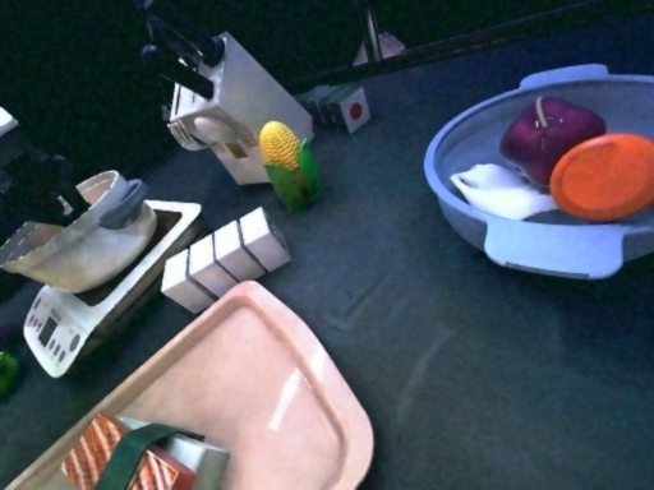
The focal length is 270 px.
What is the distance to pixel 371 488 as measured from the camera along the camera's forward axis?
0.118m

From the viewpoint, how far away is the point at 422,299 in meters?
0.163

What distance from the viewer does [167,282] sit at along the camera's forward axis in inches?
8.11

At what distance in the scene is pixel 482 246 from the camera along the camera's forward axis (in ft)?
0.467

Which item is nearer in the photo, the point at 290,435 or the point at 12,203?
the point at 290,435

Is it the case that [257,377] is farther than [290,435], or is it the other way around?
[257,377]

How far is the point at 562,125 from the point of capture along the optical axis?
4.48 inches

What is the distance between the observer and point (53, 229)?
277 millimetres

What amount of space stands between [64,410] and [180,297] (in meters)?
0.129

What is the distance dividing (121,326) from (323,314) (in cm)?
18.2

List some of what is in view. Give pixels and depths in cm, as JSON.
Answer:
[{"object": "orange round toy", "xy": [585, 171], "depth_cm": 9.9}, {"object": "white pot", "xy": [120, 230], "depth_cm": 23.5}]

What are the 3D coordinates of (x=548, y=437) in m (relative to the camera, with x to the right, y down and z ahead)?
(0.087, 0.076, 0.108)

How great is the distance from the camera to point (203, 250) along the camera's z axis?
216mm

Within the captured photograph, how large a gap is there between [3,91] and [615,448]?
900mm

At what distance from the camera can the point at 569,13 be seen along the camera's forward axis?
11.23 inches

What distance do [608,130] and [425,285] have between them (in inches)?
5.42

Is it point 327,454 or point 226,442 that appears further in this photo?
point 226,442

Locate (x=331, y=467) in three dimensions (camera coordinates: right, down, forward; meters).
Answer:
(0.002, 0.102, 0.125)
